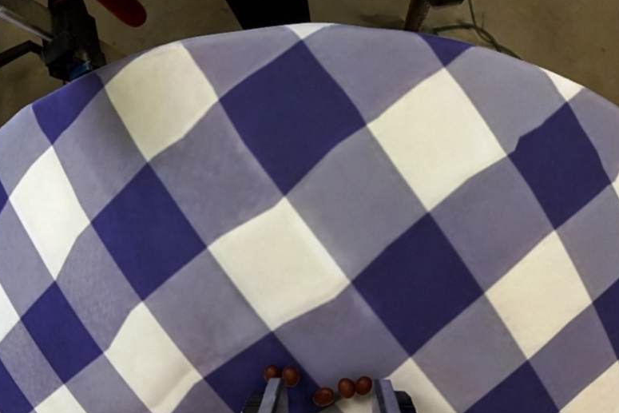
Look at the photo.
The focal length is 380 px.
Question: Give the up/down error between the gripper's forward axis and the spot at (231,38), measured in the wrist camera view. Report lengths in inches. Reply in plain English.
Answer: Nudge it 5.8 inches up.

Question: Compute the distance along the gripper's forward axis from the finger tips to the spot at (231,38). Report lengths in inches. Reply in plain English.
Answer: The spot at (231,38) is 0.3 inches ahead.

Question: If the gripper were to line up with the spot at (231,38), would it shift left or right? Reply in plain English.
Answer: left

